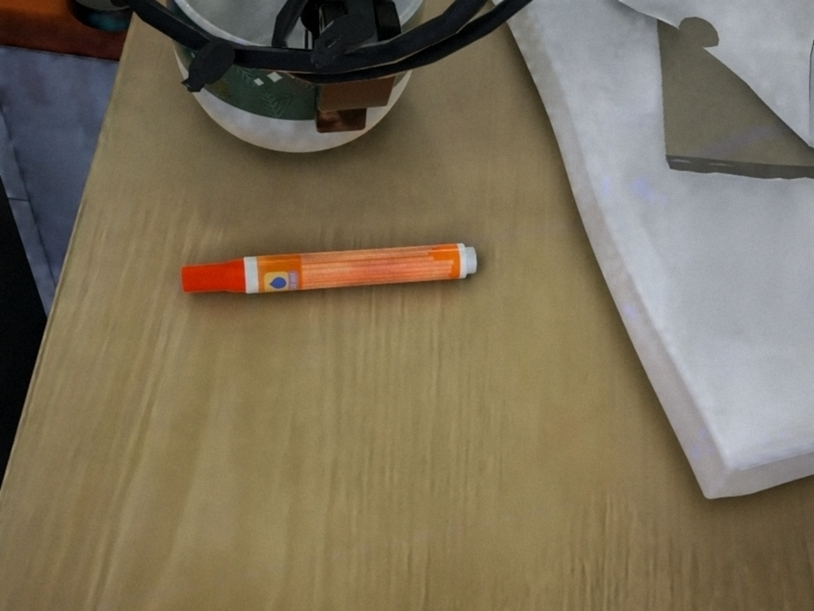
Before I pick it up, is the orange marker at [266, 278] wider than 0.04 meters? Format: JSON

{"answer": false}

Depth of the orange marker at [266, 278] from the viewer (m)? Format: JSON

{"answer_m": 0.542}

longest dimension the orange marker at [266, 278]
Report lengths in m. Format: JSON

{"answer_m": 0.104}

